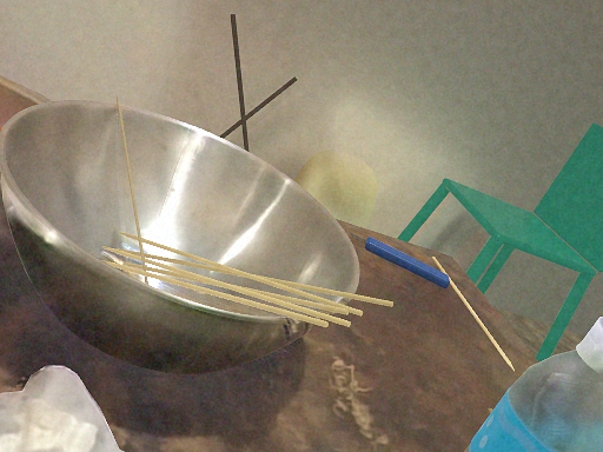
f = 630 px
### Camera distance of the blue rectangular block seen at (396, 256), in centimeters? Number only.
73.5

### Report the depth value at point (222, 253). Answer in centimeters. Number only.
51.5

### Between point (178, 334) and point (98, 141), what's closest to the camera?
point (178, 334)

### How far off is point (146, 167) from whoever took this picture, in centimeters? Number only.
50.4

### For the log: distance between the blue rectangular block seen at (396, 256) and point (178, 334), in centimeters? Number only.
44.5

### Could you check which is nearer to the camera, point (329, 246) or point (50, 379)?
point (50, 379)

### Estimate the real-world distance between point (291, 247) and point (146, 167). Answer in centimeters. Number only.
13.3

